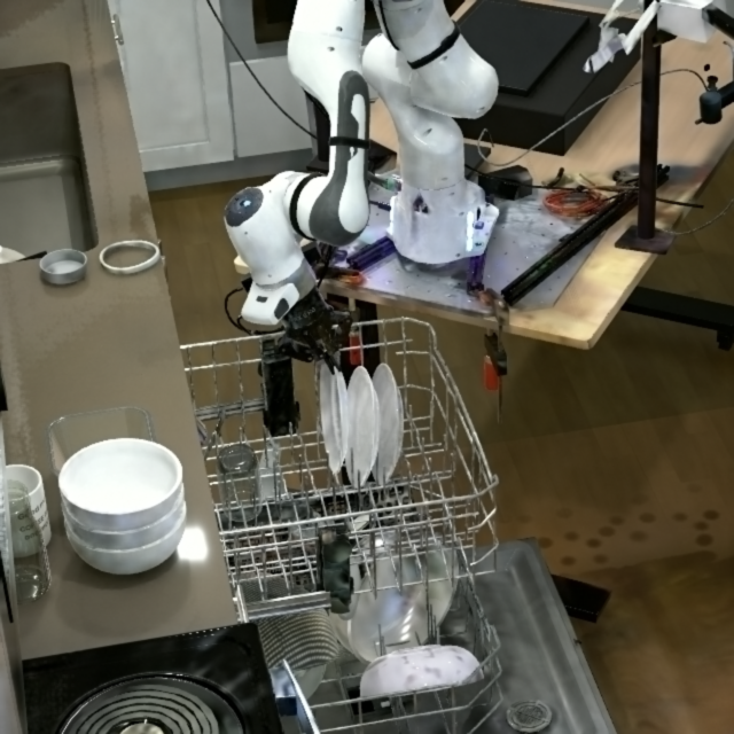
Input: From the white plate located at (337, 390), how far is the spot at (91, 366)?
Output: 0.43 m.
Input: Of the spot at (197, 567) and the white plate located at (337, 390), which has the smaller depth?
Output: The spot at (197, 567).
Input: which of the spot at (33, 249) and the spot at (91, 366) does the camera see from farther away
Output: The spot at (33, 249).
Input: From the camera, how far is the clear glass located at (241, 481)?
Output: 3.41 m.
Input: Report the depth value at the spot at (588, 688).
Output: 3.69 m.
Input: Can you estimate how far the spot at (41, 328) is from the clear glass located at (241, 481)?
Output: 0.40 m.
Input: Could you estimate how far the spot at (41, 328) is from the camera?
Output: 3.43 m.
Input: Tell me how far into the scene the spot at (479, 732) sits, measured from the camera.
Output: 3.67 m.
